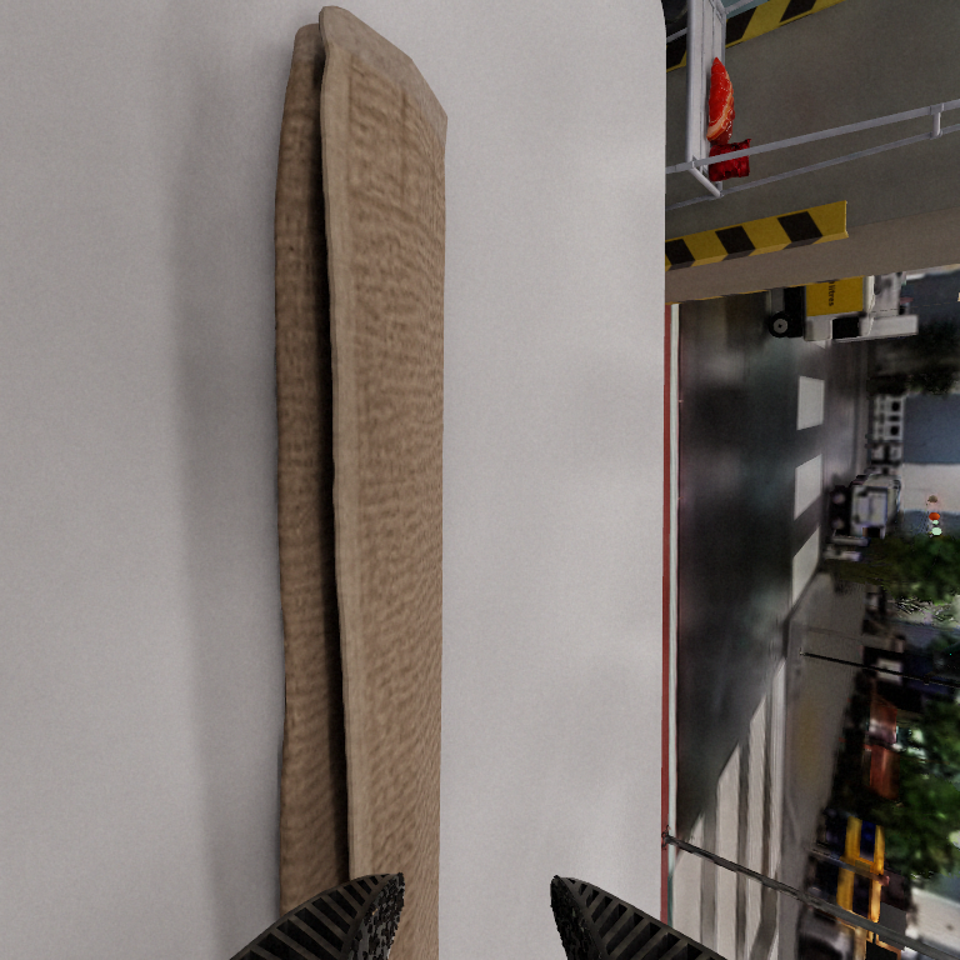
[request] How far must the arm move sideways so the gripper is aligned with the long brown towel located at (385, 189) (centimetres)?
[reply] left: 3.5
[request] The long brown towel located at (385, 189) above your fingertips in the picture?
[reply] yes
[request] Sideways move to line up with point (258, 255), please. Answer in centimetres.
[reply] left: 8.5
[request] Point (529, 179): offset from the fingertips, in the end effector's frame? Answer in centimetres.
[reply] right: 3.2 / up: 26.1 / forward: 25.3
